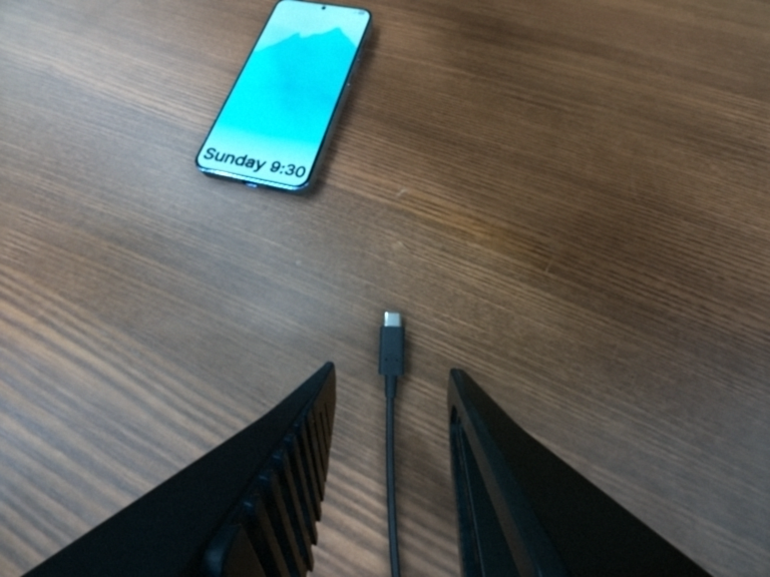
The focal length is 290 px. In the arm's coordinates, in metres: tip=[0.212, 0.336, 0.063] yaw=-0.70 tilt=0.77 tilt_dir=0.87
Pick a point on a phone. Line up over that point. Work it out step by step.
Phone: at (253, 132)
Spot straight below the gripper: (392, 378)
Error right in the image ≈ -0.085 m
Error up in the image ≈ 0.136 m
Image right, in the arm's axes = (cos(yaw), sin(yaw)) = (cos(-0.70), sin(-0.70)) = (0.765, -0.644)
Image up, in the arm's axes = (-sin(yaw), cos(yaw)) = (0.644, 0.765)
Move = error right × image right + error up × image up = -0.085 × (0.765, -0.644) + 0.136 × (0.644, 0.765) = (0.023, 0.159) m
Target = tip + move = (0.212, 0.336) + (0.023, 0.159) = (0.235, 0.495) m
Length of the move = √(0.023² + 0.159²) = 0.161 m
Lined up before the move (within 0.02 m)? 0.161 ≥ 0.02, so no
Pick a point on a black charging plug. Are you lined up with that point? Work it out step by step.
Black charging plug: at (387, 352)
Spot straight below the gripper: (392, 378)
Error right in the image ≈ -0.002 m
Error up in the image ≈ 0.012 m
Image right, in the arm's axes = (cos(yaw), sin(yaw)) = (cos(-0.70), sin(-0.70)) = (0.765, -0.644)
Image up, in the arm's axes = (-sin(yaw), cos(yaw)) = (0.644, 0.765)
Move = error right × image right + error up × image up = -0.002 × (0.765, -0.644) + 0.012 × (0.644, 0.765) = (0.006, 0.010) m
Target = tip + move = (0.212, 0.336) + (0.006, 0.010) = (0.218, 0.346) m
Length of the move = √(0.006² + 0.010²) = 0.012 m
Lined up (within 0.02 m)? 0.012 < 0.02, so yes
